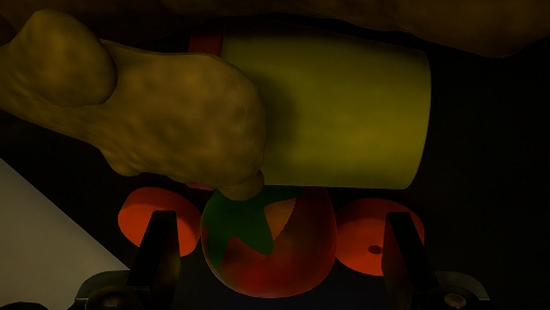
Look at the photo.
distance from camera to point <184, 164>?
Estimated at 11.3 centimetres.
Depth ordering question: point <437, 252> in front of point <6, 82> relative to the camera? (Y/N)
N.
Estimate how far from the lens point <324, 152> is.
Somewhere near 13.3 centimetres.
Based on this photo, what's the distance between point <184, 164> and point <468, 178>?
Roughly 10.9 centimetres.
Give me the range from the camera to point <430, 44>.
Approximately 15.3 centimetres.
